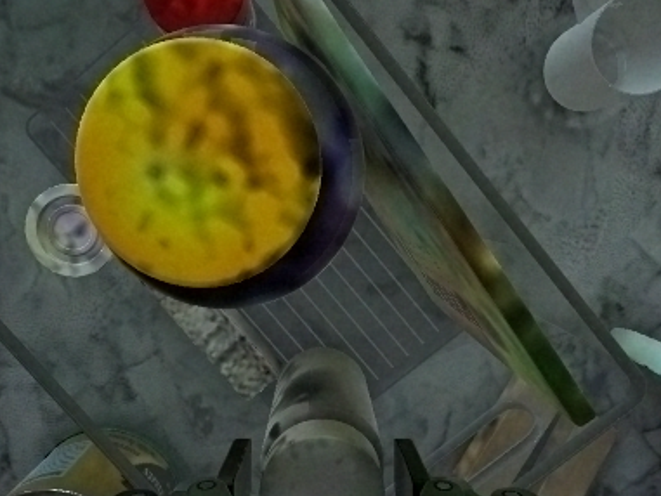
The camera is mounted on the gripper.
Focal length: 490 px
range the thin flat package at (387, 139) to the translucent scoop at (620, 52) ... 22.2 cm
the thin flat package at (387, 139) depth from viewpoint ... 11.4 cm
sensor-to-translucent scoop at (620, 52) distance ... 26.5 cm
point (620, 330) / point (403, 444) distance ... 17.0 cm
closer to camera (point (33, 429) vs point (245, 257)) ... point (245, 257)
